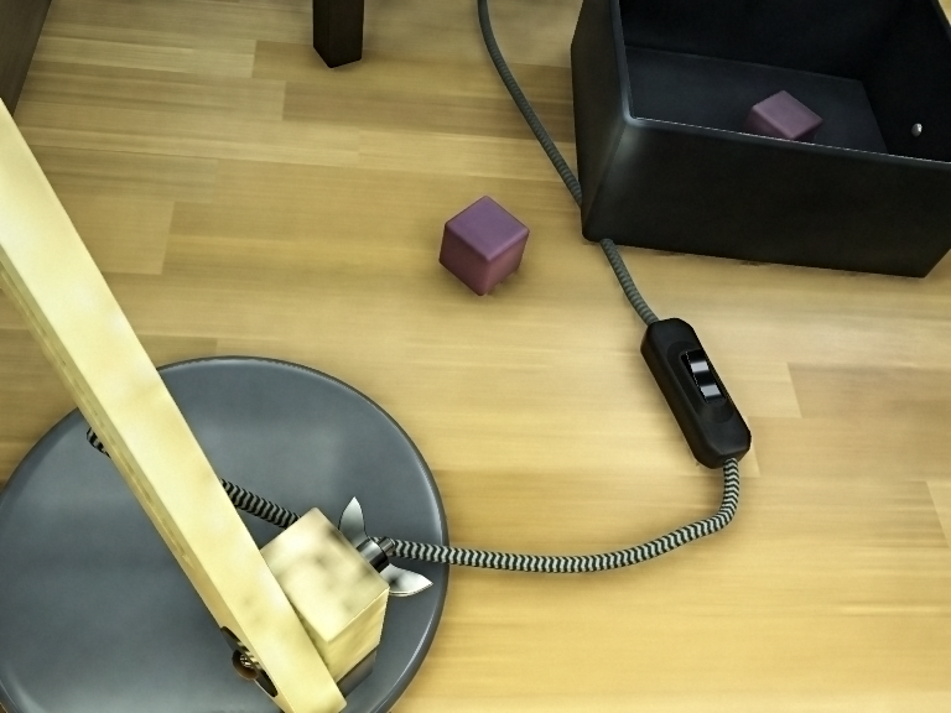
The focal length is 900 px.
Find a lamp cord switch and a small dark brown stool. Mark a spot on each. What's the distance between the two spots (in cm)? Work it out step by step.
Lamp cord switch: at (702, 409), depth ≈ 33.8 cm
Small dark brown stool: at (339, 32), depth ≈ 42.1 cm
Gap across the image ≈ 22.7 cm
Depth gap = 42.1 − 33.8 = 8.3 cm
Distance = √(gap across the image² + depth gap²) = √(22.7² + 8.3²) = 24.2 cm
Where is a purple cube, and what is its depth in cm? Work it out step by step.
Position in the image: (476, 246)
Edges: (455, 276), (509, 212)
Apparent size = √((509 − 455)² + (276 − 212)²) = 84 px
Physical size ≈ 3.4 cm
Distance from the camera = focal length × physical size / apparent size = 900 × 3.4 / 84 = 36.4 cm
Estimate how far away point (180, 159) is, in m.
0.39
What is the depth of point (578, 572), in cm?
30.7
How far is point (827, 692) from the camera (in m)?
0.30
